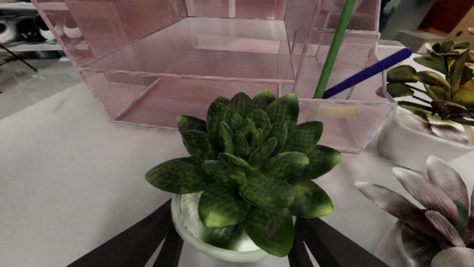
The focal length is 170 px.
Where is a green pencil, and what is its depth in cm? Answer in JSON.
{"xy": [343, 25], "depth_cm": 17.6}
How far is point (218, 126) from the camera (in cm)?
7.7
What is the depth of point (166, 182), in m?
0.063
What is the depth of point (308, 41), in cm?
13.0
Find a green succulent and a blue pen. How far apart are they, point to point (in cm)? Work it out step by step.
Green succulent: pixel (236, 182), depth ≈ 5.6 cm
Blue pen: pixel (400, 53), depth ≈ 16.0 cm
Gap across the image ≈ 17.8 cm
Depth gap = 16.0 - 5.6 = 10.4 cm
Total distance = √(gap across the image² + depth gap²) = √(17.8² + 10.4²) = 20.6 cm
